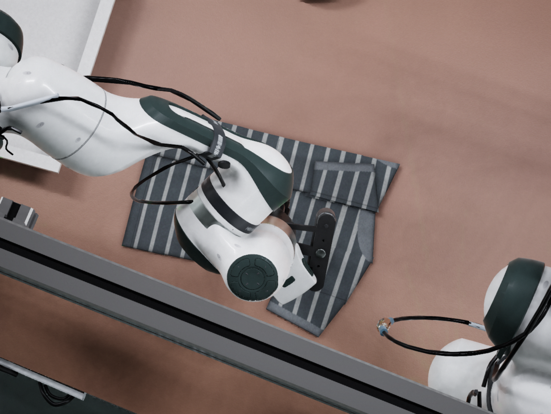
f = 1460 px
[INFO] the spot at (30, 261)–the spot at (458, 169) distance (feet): 4.3
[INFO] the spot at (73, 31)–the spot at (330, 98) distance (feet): 1.5
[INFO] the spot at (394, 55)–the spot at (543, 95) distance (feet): 0.8
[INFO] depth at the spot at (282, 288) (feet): 7.0
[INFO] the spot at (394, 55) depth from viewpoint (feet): 8.1
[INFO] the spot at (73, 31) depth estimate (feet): 8.1
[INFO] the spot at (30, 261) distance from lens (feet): 3.9
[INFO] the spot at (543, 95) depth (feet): 8.0
